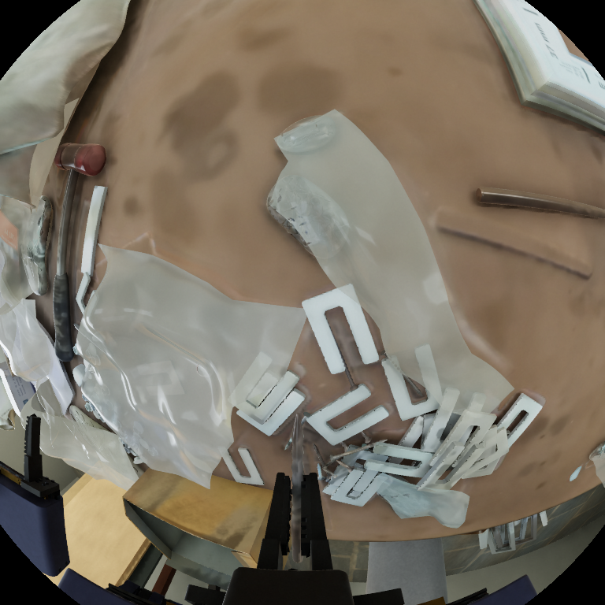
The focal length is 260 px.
<question>Please compare the white packer at (358, 332) and the clear bag at (24, 334) and say which is nearer to the camera.</question>
<answer>white packer</answer>
<question>Please compare the red headed hammer at (90, 165) and pixel (308, 55) and say which is nearer to the camera.</question>
<answer>pixel (308, 55)</answer>
<question>Please compare pixel (293, 469) and the translucent plastic bag at (150, 342) and say which is nearer to the camera.</question>
<answer>pixel (293, 469)</answer>
<question>Please compare pixel (84, 415) and pixel (311, 514) and say which is nearer to the camera.</question>
<answer>pixel (311, 514)</answer>
<question>Please compare pixel (336, 96) and pixel (135, 208) and say which is nearer to the camera.</question>
<answer>pixel (336, 96)</answer>
<question>depth from camera for pixel (258, 448)
(in millimeters) Just the number.</question>
<answer>194</answer>
